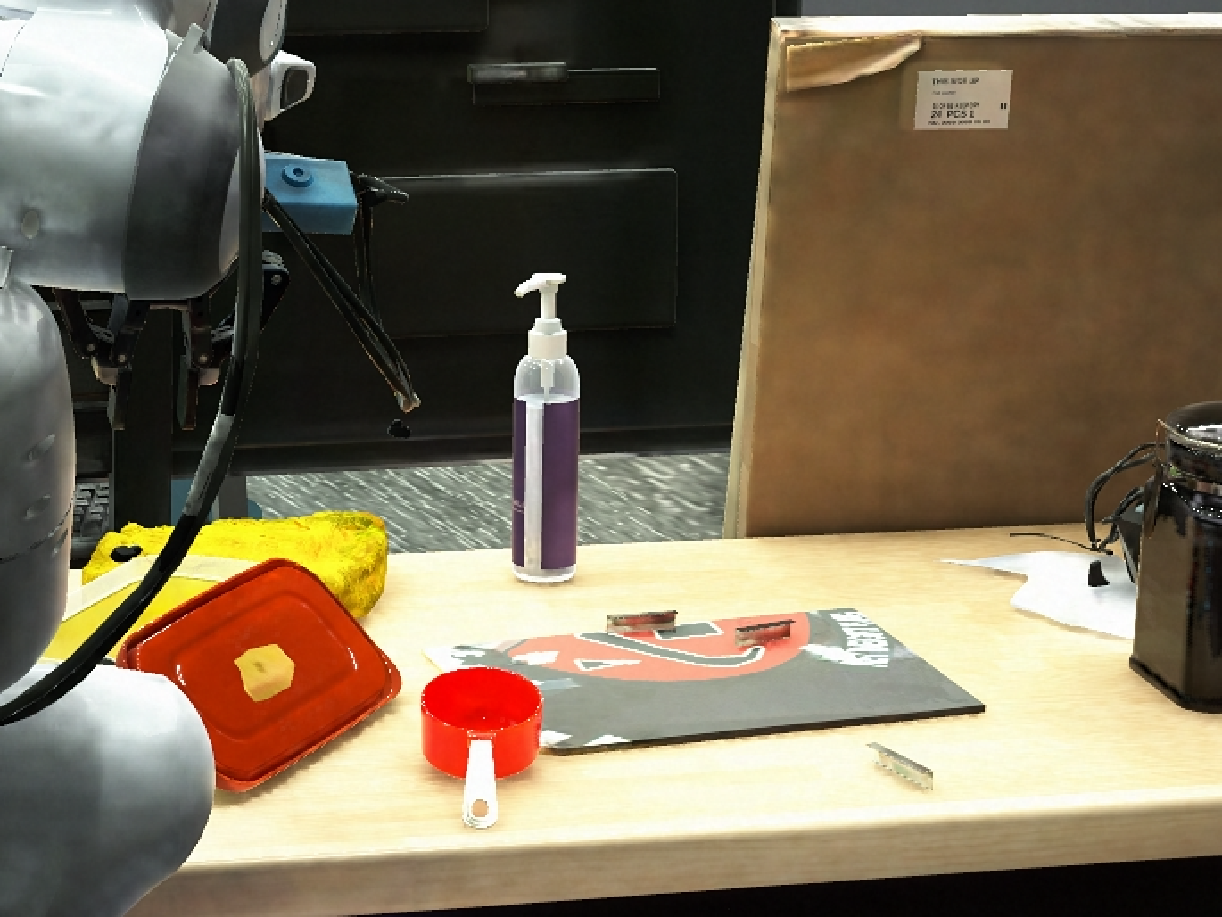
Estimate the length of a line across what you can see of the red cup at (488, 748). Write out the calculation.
Real size ≈ 7.0 cm
Endpoints: (421, 748), (538, 748)
Size in pixels = 538 - 421 = 117 px
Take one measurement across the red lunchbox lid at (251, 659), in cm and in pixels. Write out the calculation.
Real size ≈ 11.9 cm
Endpoints: (205, 590), (312, 750)
Size in pixels = √((312 - 205)² + (750 - 590)²) = 192 px
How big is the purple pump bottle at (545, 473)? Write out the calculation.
Real size ≈ 15.5 cm
Endpoints: (545, 359), (545, 581)
Size in pixels = 581 - 359 = 222 px
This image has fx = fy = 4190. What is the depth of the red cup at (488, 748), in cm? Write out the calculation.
Distance from the camera = focal length × real size / size in pixels = 4190 × 7.0 / 117 = 250.7 cm
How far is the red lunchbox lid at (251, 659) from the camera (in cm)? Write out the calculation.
Distance from the camera = focal length × real size / size in pixels = 4190 × 11.9 / 192 = 259.7 cm
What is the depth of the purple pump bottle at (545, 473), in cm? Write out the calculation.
Distance from the camera = focal length × real size / size in pixels = 4190 × 15.5 / 222 = 292.5 cm
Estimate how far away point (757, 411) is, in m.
2.978
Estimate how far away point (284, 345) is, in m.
3.734
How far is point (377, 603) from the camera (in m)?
2.826
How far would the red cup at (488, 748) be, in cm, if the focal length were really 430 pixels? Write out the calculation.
Distance from the camera = focal length × real size / size in pixels = 430 × 7.0 / 117 = 25.7 cm
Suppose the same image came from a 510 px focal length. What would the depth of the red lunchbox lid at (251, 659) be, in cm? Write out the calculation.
Distance from the camera = focal length × real size / size in pixels = 510 × 11.9 / 192 = 31.6 cm
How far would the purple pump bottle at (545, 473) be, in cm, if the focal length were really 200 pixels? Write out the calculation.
Distance from the camera = focal length × real size / size in pixels = 200 × 15.5 / 222 = 14.0 cm
